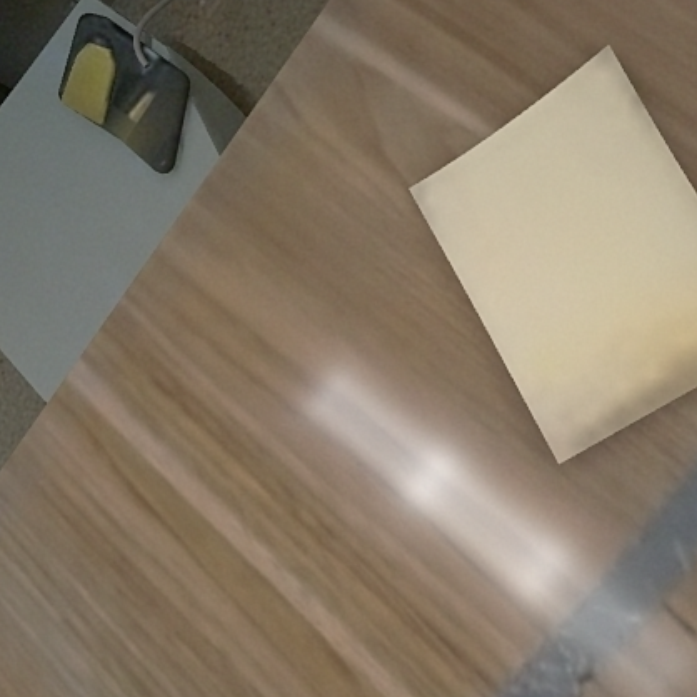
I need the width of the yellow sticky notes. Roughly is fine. 0.08m
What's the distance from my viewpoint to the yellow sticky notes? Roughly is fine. 0.19m
